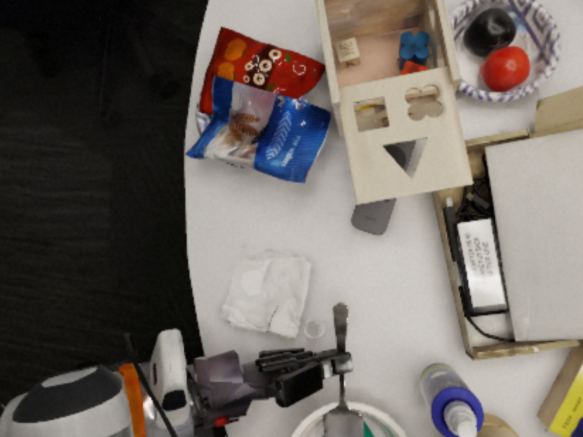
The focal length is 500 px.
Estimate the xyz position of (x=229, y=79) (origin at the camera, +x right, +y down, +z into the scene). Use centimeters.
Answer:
(-7.9, -17.8, 63.5)

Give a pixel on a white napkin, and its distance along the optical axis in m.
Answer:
(273, 303), 0.656 m

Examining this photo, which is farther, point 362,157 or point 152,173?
point 152,173

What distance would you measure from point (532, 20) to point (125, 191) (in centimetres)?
126.2

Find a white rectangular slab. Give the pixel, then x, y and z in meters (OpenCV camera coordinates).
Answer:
[566, 301], at (0.311, 0.094, 0.552)

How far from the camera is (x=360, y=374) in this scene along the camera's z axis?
64.1 cm

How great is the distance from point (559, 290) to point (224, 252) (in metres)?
0.420

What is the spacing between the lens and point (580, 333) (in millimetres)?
545

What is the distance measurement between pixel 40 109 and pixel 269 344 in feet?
4.457

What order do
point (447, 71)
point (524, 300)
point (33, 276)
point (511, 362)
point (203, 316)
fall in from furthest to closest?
point (33, 276)
point (203, 316)
point (511, 362)
point (524, 300)
point (447, 71)

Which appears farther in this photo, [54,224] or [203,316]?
[54,224]

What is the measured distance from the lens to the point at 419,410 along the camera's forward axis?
62.4 centimetres

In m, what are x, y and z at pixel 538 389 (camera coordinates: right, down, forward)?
(0.303, 0.210, 0.604)

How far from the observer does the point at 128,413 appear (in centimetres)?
45.1

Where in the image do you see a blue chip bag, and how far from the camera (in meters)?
(287,135), 0.605 meters

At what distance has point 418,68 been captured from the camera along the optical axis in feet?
1.979

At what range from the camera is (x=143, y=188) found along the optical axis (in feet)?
5.089

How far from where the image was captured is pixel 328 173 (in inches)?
26.51

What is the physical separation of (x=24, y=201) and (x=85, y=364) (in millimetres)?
1106

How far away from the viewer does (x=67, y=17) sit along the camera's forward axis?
1.017 meters

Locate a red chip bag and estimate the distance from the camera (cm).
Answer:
(290,77), 63.0 cm
